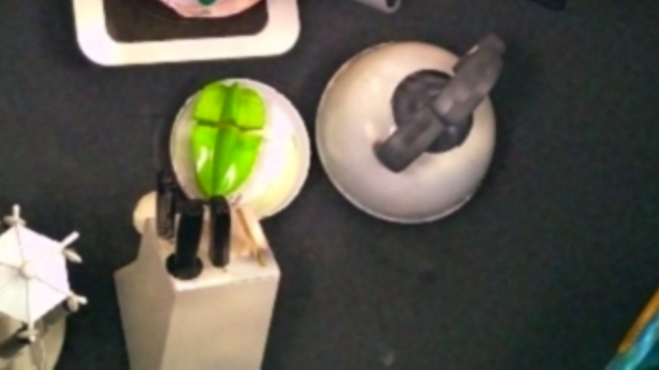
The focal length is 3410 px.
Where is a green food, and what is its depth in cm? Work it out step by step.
Pixel: (211, 147)
Edge pixels: (195, 160), (254, 163)
Span in the image = √((254 - 195)² + (163 - 160)²) = 59 px
Real span ≈ 4.0 cm
Depth = focal length × real span / span in the image = 3410 × 4.0 / 59 = 231.2 cm
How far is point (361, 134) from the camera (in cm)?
228.4
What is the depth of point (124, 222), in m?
2.29
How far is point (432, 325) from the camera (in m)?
2.34
